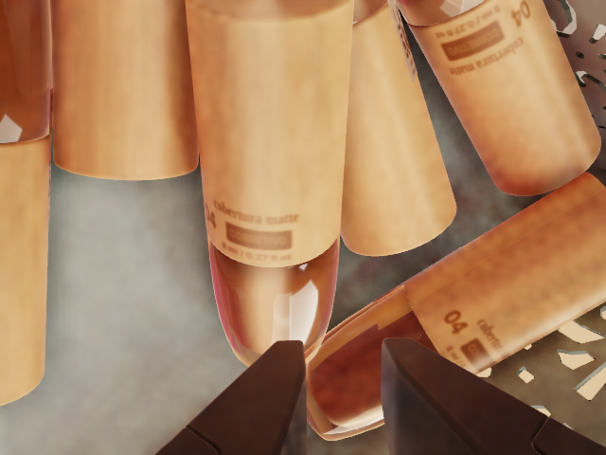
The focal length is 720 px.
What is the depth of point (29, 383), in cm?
13.9
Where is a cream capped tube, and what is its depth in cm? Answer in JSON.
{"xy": [290, 304], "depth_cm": 14.5}
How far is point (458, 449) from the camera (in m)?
0.072
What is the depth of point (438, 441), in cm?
7.8
